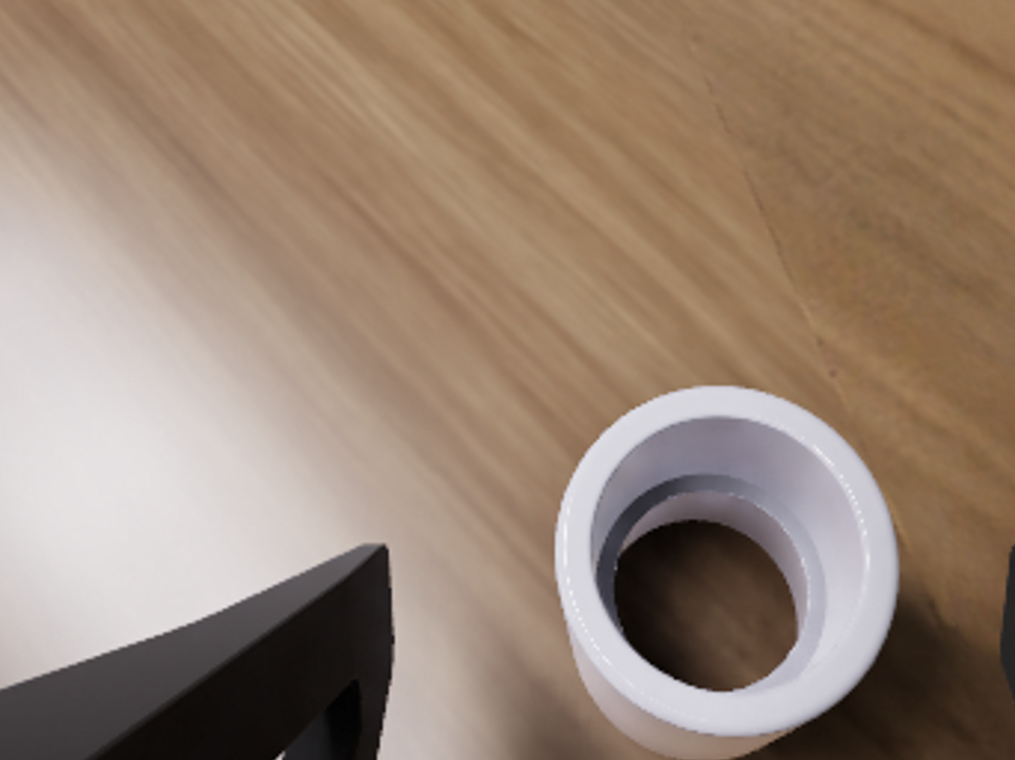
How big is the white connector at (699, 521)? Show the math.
Real size ≈ 3.3 cm
Endpoints: (641, 404), (801, 724)
Size in pixels = sqrt((801 - 641)^2 + (724 - 404)^2) = 358 px
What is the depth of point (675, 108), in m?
0.179
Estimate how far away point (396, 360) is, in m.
0.157
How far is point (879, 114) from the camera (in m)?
0.178
